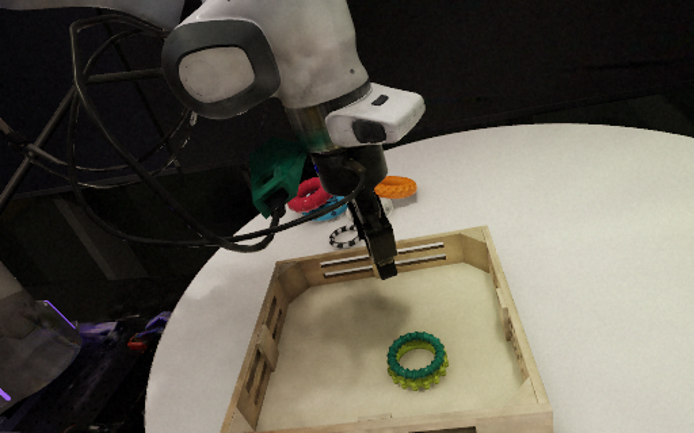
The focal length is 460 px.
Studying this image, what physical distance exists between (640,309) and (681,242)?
0.436 feet

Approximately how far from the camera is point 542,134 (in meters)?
0.91

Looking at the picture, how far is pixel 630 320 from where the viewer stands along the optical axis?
48.7 centimetres

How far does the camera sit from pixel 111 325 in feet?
2.78

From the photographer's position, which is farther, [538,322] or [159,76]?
[159,76]

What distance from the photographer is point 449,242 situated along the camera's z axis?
2.031ft

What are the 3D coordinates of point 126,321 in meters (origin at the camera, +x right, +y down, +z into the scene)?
(-0.430, 0.205, 0.891)

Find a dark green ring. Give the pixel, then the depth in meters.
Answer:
(393, 349), 0.506 meters

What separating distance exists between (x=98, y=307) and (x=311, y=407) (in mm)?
697

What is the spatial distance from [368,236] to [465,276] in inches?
8.44

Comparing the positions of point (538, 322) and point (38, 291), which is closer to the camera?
point (538, 322)

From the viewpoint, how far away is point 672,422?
38.9cm

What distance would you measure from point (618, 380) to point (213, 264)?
0.63 meters

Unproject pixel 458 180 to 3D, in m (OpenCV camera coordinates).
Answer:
(0.205, -0.066, 0.838)

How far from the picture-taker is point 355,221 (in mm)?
500

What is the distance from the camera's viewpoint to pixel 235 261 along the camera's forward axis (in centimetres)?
80.4

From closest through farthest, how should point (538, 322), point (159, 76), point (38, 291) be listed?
point (538, 322) → point (159, 76) → point (38, 291)

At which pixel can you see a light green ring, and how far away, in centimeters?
(399, 379), 48.6 centimeters

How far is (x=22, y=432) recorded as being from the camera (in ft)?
2.35
